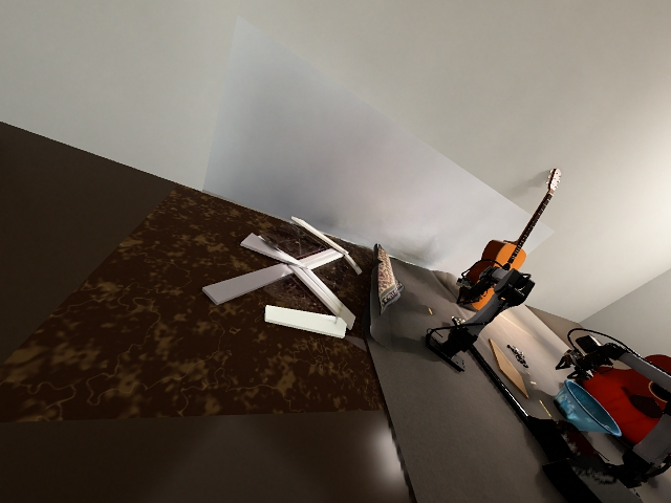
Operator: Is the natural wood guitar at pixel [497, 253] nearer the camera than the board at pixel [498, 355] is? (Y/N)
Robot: N
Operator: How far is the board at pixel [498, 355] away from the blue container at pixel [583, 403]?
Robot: around 18.0 in
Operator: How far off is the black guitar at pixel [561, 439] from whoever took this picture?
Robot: around 32.5 in
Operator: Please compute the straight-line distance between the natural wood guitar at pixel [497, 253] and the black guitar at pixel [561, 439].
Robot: around 36.9 in
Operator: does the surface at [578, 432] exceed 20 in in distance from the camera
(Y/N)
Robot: Y
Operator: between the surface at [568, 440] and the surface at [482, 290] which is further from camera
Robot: the surface at [482, 290]
